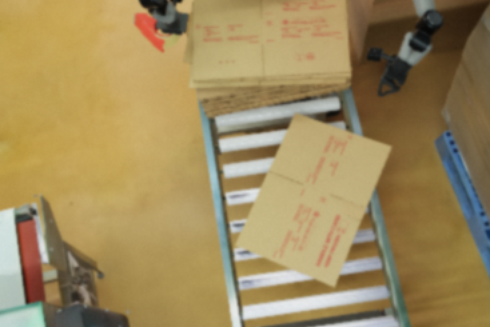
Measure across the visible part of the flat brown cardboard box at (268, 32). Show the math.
Real size ≈ 53.0 cm
Edges: (193, 37), (346, 28)
Apparent size = √((346 − 193)² + (37 − 28)²) = 153 px
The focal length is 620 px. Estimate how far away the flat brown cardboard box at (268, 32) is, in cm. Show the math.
Distance = focal length × real size / apparent size = 620 × 53.0 / 153 = 214.8 cm
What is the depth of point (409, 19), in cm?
283.0
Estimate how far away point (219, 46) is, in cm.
214.8
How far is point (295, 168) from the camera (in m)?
2.168
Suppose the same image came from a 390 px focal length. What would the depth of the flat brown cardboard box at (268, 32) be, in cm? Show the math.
Distance = focal length × real size / apparent size = 390 × 53.0 / 153 = 135.1 cm
